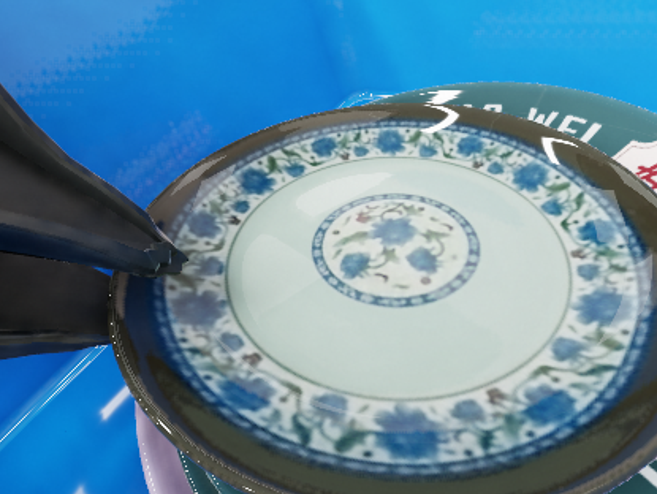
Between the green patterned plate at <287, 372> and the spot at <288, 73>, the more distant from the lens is the spot at <288, 73>.
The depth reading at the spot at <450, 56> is 21.8 cm.
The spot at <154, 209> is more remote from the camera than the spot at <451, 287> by 2.0 cm.
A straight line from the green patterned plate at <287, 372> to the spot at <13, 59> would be 15.9 cm long.
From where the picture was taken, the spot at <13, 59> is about 14.7 cm away.
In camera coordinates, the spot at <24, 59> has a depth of 14.9 cm.
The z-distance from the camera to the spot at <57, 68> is 15.5 cm.
